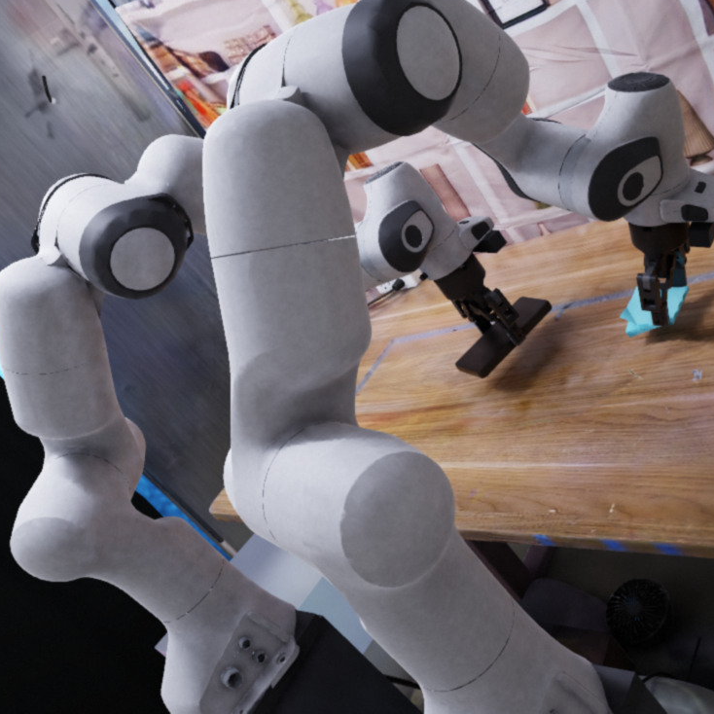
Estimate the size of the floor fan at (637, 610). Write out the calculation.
True span ≈ 15.6 cm
Opposite edges: (615, 589), (665, 638)
Apparent span = √((665 - 615)² + (638 - 589)²) = 70 px
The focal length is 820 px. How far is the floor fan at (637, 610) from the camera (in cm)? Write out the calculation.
Distance = focal length × true span / apparent span = 820 × 15.6 / 70 = 182.7 cm
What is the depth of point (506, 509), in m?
1.074
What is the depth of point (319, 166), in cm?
58.3
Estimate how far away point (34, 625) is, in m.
2.398
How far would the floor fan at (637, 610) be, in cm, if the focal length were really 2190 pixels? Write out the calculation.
Distance = focal length × true span / apparent span = 2190 × 15.6 / 70 = 488.1 cm
